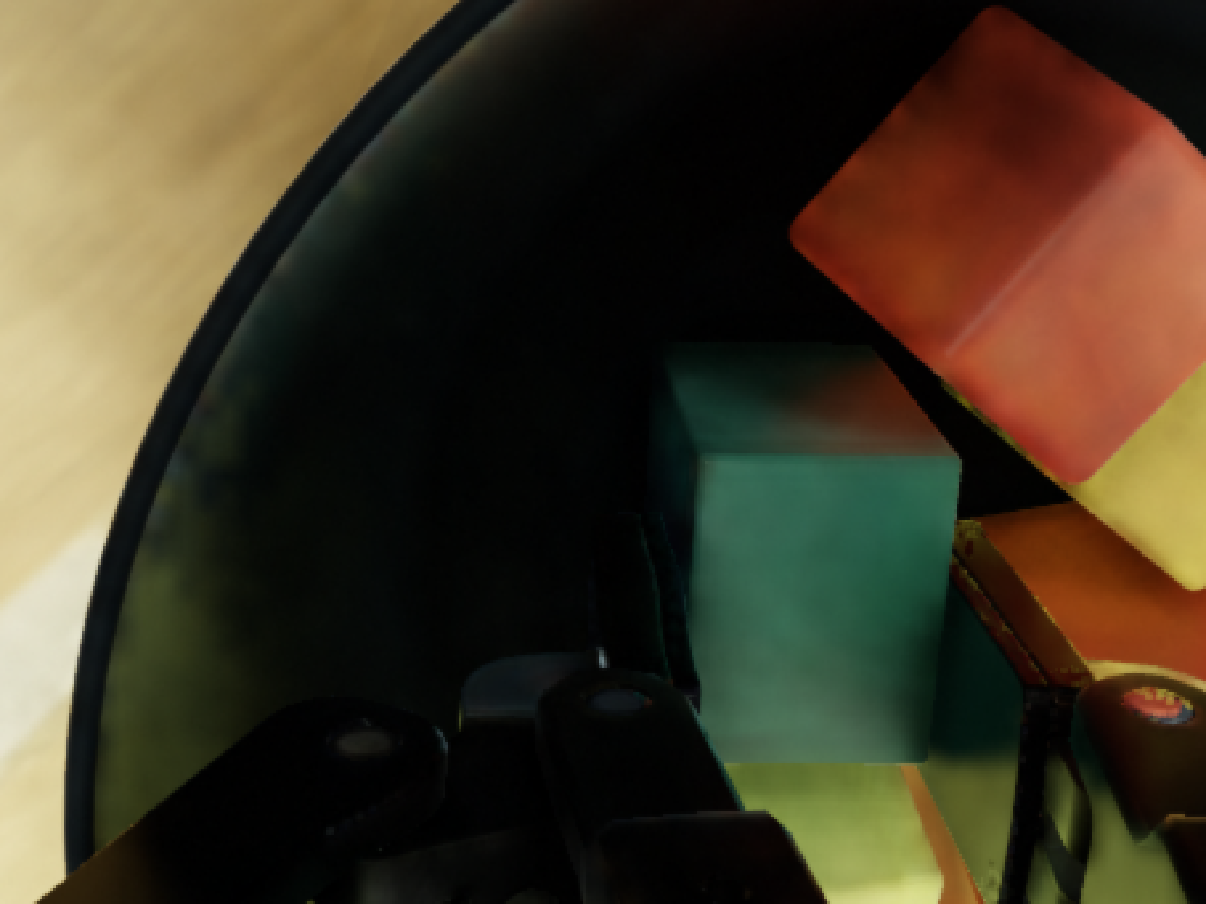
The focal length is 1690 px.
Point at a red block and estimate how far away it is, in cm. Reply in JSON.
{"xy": [1061, 234], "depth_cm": 13.9}
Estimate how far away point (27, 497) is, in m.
0.184
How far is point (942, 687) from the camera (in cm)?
15.5
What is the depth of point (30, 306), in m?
0.177
